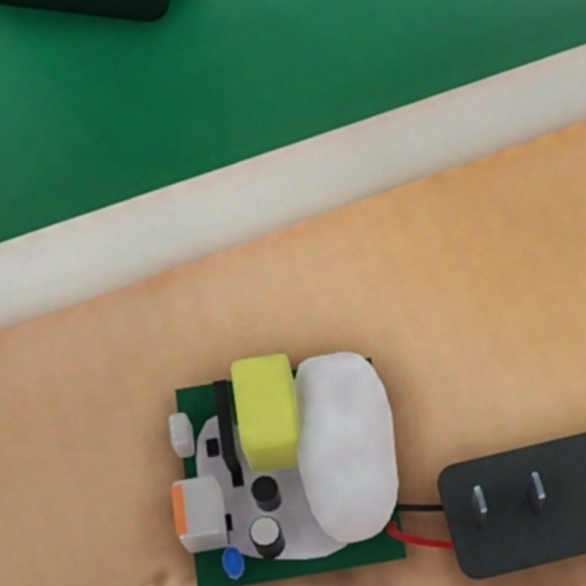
Q1. How far into the scene is the circuit board near (x=246, y=448), counting from the camera?
A1. From where the picture was taken, the circuit board near (x=246, y=448) is about 10.0 inches away.

Q2. From this vantage point, how far off is the point at (x=421, y=252)?
A2. Measured from the camera, the point at (x=421, y=252) is 11.6 inches away.

Q3. Is the point at (x=215, y=339) in excess of 23 inches from the lens? Answer yes or no.
A3. No.

Q4. distance camera the point at (x=582, y=569)
A4. From where the picture was taken, the point at (x=582, y=569) is about 10.1 inches away.

Q5. Which is at a greater distance from the camera, the point at (x=390, y=467) or the point at (x=569, y=107)?
A5. Between the point at (x=390, y=467) and the point at (x=569, y=107), the one lying at greater depth is the point at (x=569, y=107).

Q6. please estimate depth for the point at (x=153, y=233)
A6. In camera coordinates, the point at (x=153, y=233) has a depth of 12.1 inches.

